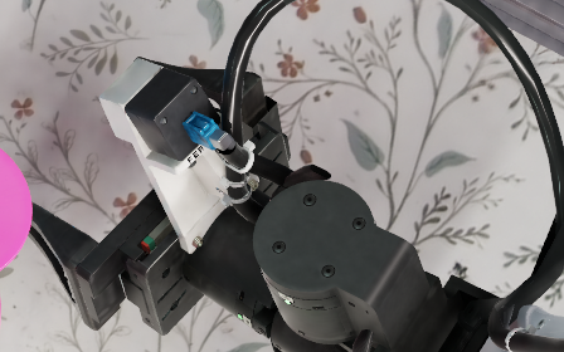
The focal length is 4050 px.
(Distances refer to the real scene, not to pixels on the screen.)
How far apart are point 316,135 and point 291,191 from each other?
10.49 inches

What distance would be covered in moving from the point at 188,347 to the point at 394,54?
0.194 m

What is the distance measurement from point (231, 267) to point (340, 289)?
0.360 feet

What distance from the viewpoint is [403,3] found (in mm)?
2147

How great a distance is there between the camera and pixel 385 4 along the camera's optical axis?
2.146 meters

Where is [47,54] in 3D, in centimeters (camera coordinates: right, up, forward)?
(-12.3, 6.4, 212.7)

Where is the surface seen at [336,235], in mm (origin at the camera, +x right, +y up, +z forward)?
(25, -27, 1844)

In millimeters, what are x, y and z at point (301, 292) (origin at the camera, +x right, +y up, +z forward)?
(9, -53, 1835)

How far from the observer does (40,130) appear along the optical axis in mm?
2115

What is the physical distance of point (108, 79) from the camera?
6.971 ft

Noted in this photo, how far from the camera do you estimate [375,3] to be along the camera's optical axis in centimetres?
214.6

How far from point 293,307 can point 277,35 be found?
313 millimetres

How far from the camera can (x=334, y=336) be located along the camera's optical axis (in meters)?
1.875

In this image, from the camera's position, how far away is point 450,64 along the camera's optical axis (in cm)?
213.9

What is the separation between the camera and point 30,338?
2.083 m

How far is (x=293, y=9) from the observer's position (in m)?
2.142
